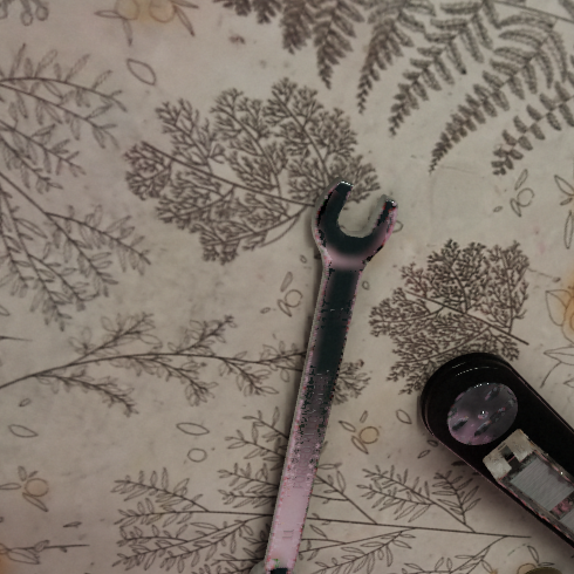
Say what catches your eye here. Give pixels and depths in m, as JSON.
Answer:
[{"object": "wrench", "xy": [343, 255], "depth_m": 0.266}, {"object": "black stapler", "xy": [506, 421], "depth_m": 0.303}]

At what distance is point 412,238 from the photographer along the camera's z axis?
0.903ft

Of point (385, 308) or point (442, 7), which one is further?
point (385, 308)

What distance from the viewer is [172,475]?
0.297 metres

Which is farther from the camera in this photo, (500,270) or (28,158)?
(500,270)

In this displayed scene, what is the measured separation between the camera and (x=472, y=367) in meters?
0.292

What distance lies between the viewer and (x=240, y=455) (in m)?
0.299

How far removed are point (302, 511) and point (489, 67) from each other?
0.540ft

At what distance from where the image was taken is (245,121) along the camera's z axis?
248 mm

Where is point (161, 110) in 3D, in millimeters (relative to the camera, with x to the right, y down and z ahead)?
(-36, -50, 242)

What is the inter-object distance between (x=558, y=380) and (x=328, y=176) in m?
0.123

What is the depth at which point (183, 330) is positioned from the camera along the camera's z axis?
0.896 feet

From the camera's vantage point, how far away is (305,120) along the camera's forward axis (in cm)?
25.1

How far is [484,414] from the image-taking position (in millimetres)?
299

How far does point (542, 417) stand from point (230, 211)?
0.141 meters

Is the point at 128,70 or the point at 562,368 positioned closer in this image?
the point at 128,70

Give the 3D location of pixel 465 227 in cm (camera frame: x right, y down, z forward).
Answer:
(5.9, -1.9, 27.7)

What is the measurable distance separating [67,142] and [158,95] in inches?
1.15
